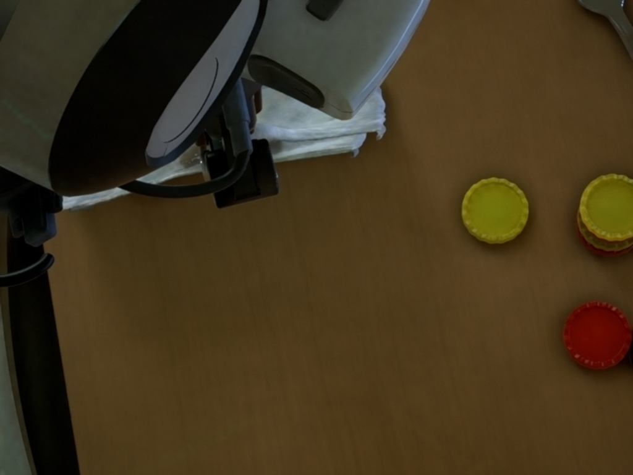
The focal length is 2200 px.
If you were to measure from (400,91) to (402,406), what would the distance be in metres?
0.160

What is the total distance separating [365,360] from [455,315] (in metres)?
0.049

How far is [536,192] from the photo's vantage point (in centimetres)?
107.6

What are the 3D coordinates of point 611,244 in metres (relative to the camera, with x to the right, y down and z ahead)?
(0.141, 0.003, 1.055)

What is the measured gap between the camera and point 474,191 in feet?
3.514

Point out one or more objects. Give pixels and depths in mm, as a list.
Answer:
- red disc (590, 328): 1051 mm
- yellow disc (500, 206): 1069 mm

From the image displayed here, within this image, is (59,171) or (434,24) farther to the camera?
(434,24)

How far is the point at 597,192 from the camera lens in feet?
3.448

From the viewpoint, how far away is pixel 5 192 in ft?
2.668

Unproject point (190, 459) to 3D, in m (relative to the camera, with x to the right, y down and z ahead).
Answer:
(-0.059, 0.104, 1.036)

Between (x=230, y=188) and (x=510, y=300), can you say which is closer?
(x=230, y=188)

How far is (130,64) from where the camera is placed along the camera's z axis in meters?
0.678

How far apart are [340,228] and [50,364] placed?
309mm

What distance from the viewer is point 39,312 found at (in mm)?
1326

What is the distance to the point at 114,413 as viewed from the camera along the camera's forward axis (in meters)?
1.042

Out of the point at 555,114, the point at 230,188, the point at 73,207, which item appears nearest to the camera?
the point at 230,188

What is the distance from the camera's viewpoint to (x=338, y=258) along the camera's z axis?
1066mm

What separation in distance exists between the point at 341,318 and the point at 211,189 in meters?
0.244
